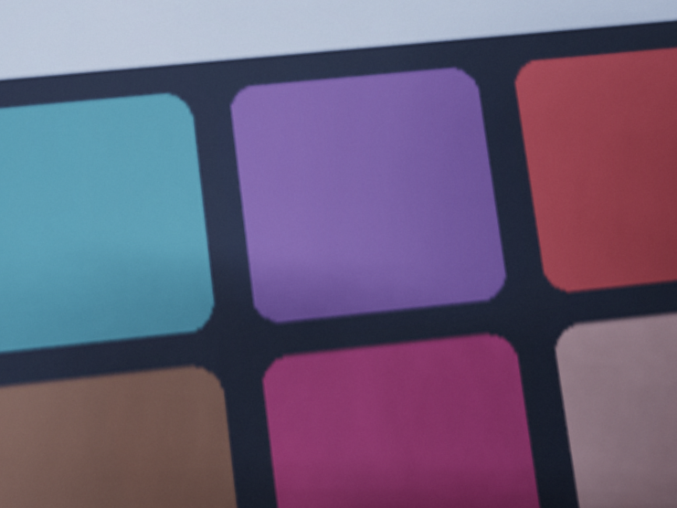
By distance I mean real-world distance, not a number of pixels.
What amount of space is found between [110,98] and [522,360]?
0.07 meters

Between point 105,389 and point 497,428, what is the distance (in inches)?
2.27

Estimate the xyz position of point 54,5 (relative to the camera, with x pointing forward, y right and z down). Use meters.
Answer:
(0.194, -0.043, -0.037)

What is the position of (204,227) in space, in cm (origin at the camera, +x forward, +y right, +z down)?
(19.1, -2.0, -0.4)

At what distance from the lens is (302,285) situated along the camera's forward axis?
192mm

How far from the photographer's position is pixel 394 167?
0.20 m

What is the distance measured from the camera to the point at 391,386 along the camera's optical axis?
0.628 ft

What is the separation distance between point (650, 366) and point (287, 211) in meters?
0.06

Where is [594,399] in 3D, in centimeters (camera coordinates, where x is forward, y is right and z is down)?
(19.6, 3.8, 2.2)

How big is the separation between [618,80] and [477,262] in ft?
0.12

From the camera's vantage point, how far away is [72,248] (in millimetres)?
188

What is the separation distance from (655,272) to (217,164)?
0.224 feet

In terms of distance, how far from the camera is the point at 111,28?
0.637ft

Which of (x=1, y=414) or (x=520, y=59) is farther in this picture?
(x=520, y=59)

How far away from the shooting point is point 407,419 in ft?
0.63

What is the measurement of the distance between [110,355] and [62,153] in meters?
0.03

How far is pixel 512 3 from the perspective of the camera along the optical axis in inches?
8.04

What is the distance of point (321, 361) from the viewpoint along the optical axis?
190 millimetres

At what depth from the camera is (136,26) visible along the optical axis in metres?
0.20
